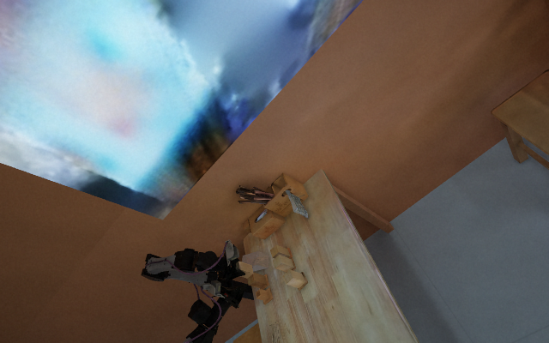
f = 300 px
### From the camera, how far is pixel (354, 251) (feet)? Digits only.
3.7

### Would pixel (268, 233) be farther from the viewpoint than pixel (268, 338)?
Yep.

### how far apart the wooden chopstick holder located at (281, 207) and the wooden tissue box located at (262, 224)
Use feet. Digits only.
0.4

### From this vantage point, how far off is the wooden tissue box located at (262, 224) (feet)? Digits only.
4.8

